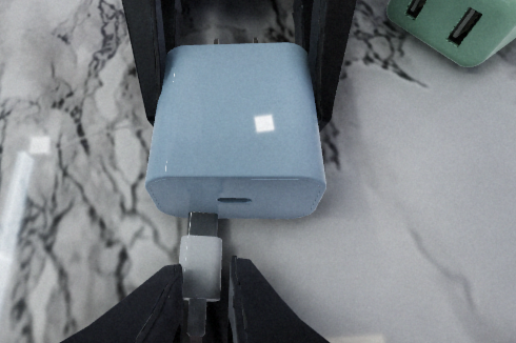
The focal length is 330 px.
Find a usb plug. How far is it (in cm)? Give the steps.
Position in the image: (197, 246)
Endpoints: (198, 335), (201, 212)
Apparent size = sqrt((201 - 198)^2 + (335 - 212)^2) = 123 px
Real size: about 3.0 cm
Distance = focal length * real size / apparent size = 330 * 3.0 / 123 = 8.0 cm
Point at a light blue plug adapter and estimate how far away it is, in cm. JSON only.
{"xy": [213, 155], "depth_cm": 7.4}
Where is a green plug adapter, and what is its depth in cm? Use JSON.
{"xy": [436, 3], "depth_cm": 11.4}
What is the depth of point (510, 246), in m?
0.090
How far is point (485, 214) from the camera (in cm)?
9.4
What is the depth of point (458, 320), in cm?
8.1
